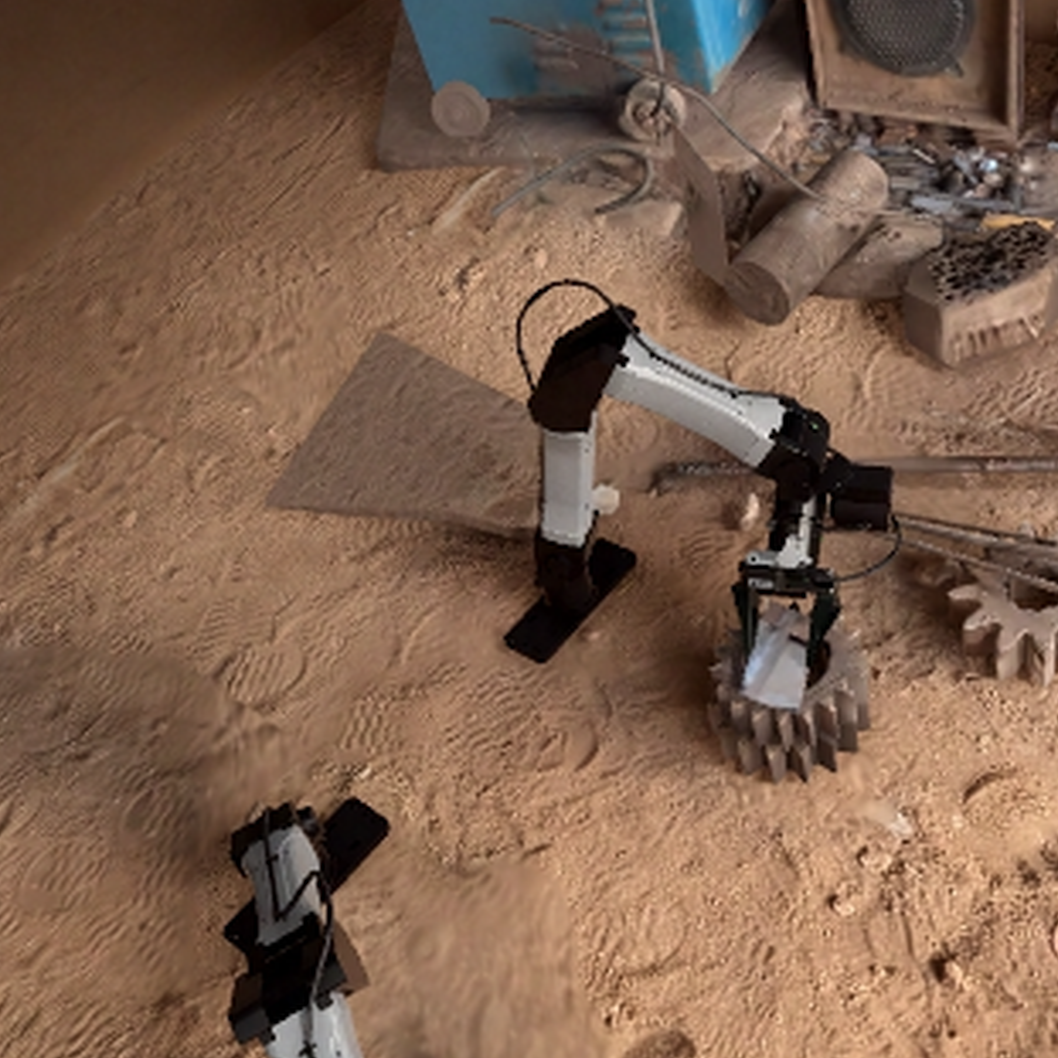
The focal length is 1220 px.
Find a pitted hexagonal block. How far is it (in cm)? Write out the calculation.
Position in the image: (995, 290)
Edges: (967, 234), (1007, 353)
Apparent span = √((1007 − 967)² + (353 − 234)²) = 126 px
Real span ≈ 17.7 cm
Distance from the camera = focal length × real span / apparent span = 1220 × 17.7 / 126 = 171.4 cm
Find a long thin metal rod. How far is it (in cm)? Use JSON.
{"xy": [981, 464], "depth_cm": 150.8}
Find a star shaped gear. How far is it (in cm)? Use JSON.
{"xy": [1005, 637], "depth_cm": 134.2}
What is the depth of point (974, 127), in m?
1.92
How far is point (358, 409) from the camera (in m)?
1.83
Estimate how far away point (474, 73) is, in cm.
201.8
